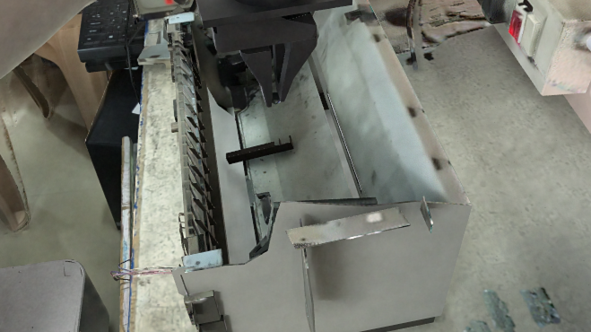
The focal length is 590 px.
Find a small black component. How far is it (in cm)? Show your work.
Location: (258, 151)
Opposite edges: (227, 159), (293, 141)
Size in pixels = √((293 − 227)² + (159 − 141)²) = 68 px
True size ≈ 6.5 cm
Distance = focal length × true size / size in pixels = 590 × 6.5 / 68 = 56.4 cm
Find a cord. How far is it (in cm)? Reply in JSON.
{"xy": [409, 17], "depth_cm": 78.0}
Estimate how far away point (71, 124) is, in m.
1.86
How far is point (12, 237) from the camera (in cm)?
156.0
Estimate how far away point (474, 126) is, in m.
0.64
